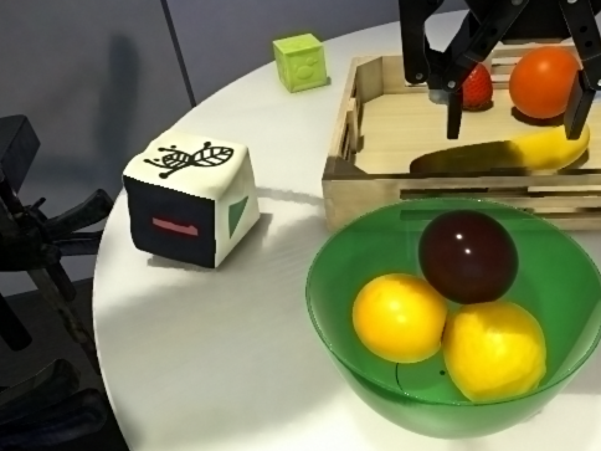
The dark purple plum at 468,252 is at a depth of 285 millimeters.
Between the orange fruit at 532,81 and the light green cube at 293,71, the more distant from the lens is the light green cube.
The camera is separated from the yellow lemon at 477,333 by 279 millimeters.
